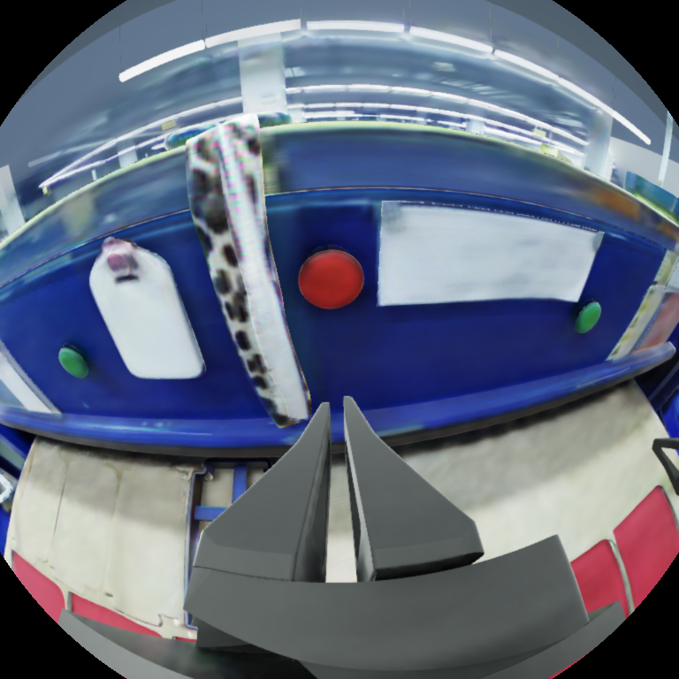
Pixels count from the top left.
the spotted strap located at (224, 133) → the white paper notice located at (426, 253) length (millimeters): 120
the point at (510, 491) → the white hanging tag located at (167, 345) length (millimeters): 419
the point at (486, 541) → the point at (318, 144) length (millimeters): 408
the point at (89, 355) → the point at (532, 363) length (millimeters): 432
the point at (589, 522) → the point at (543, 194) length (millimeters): 435
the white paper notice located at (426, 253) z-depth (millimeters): 145
